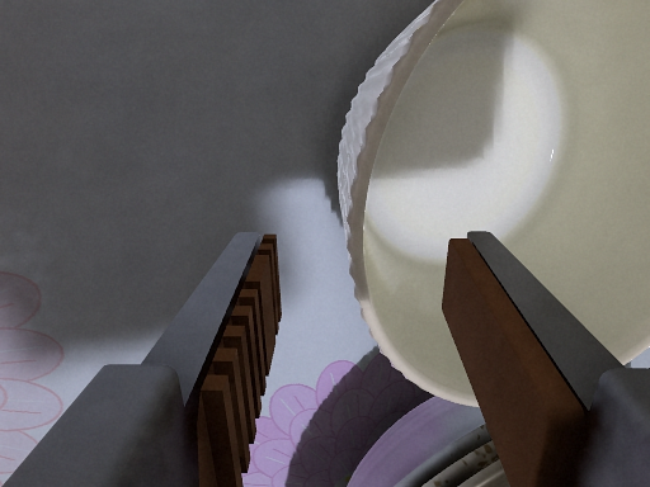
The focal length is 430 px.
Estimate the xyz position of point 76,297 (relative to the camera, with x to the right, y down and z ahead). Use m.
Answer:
(-0.075, 0.016, 0.131)

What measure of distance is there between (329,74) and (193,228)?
2.43 inches

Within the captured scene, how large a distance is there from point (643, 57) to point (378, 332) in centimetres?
10.5

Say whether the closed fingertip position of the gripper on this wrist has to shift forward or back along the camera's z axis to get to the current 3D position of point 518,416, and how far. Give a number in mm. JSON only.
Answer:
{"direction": "back", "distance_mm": 32}

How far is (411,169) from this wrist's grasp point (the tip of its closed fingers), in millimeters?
74

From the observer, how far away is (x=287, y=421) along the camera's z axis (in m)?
0.175

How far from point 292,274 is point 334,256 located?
16mm

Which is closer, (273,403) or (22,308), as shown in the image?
(22,308)

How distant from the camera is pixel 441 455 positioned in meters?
0.128

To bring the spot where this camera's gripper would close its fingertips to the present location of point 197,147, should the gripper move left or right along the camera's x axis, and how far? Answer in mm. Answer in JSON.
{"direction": "left", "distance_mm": 43}

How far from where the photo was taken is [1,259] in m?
0.121

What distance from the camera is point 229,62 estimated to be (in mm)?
118

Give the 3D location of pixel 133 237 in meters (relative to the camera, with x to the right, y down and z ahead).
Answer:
(-0.057, -0.002, 0.129)

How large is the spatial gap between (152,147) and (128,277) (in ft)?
0.135

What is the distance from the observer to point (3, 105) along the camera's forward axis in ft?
0.352

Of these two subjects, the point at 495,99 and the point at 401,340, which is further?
the point at 495,99

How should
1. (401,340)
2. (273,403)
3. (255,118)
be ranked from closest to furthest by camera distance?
(401,340) → (255,118) → (273,403)

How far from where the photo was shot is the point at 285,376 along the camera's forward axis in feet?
0.544

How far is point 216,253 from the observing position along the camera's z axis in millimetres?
138

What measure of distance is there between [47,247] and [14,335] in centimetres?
3.1

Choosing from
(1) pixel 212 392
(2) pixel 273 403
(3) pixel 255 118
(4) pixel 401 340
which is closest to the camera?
(1) pixel 212 392

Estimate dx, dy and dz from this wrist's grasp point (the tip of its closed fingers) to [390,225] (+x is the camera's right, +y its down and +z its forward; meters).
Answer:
(0.015, -0.011, 0.069)

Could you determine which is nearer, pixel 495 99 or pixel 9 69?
pixel 9 69

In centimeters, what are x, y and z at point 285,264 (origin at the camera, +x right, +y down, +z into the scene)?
(-1.4, 0.7, 14.7)

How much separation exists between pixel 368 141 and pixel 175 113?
0.068 meters

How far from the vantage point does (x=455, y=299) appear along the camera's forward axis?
6.8cm

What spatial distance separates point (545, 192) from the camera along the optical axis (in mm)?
155
